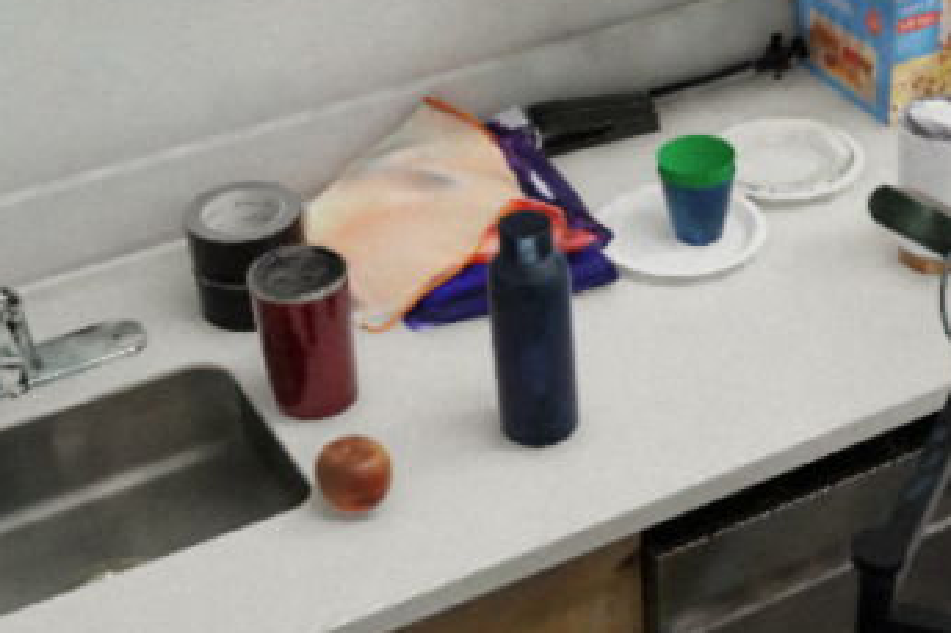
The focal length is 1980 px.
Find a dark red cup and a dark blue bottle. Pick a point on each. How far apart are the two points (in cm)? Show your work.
Dark red cup: at (299, 319), depth ≈ 172.8 cm
Dark blue bottle: at (548, 385), depth ≈ 172.3 cm
Offset across the image ≈ 22.6 cm
Depth offset = 172.8 - 172.3 = 0.5 cm
Total distance = √(offset across the image² + depth offset²) = √(22.6² + 0.5²) = 22.6 cm
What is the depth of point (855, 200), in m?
2.106
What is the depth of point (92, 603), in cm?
160.1
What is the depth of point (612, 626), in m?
1.775
